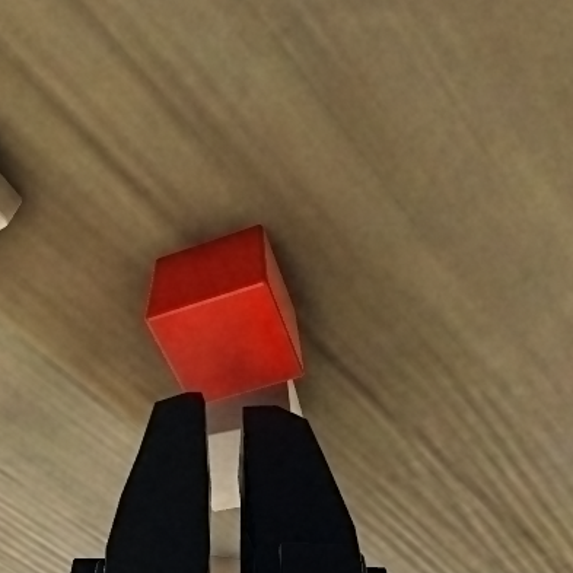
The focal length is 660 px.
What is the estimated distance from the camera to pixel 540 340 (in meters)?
0.19

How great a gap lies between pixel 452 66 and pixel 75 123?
8.4cm

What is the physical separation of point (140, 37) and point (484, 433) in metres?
0.15

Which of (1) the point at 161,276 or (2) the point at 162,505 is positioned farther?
(1) the point at 161,276

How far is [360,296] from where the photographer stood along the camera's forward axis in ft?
0.58

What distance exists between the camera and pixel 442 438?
0.682 feet

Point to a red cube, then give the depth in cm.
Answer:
(231,318), 14.5 cm

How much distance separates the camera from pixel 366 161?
159mm

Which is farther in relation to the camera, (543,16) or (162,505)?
(543,16)

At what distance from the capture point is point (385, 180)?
0.530 feet

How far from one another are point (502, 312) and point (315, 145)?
71 mm

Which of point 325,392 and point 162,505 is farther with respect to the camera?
point 325,392

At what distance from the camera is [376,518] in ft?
0.74

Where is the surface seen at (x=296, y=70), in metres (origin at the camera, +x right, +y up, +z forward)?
(0.002, 0.046, 0.147)

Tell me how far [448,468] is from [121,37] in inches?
6.31

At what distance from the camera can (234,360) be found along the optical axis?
151 millimetres

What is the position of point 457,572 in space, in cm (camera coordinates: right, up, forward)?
(6.4, -10.7, 24.5)

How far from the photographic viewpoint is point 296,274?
0.17 metres
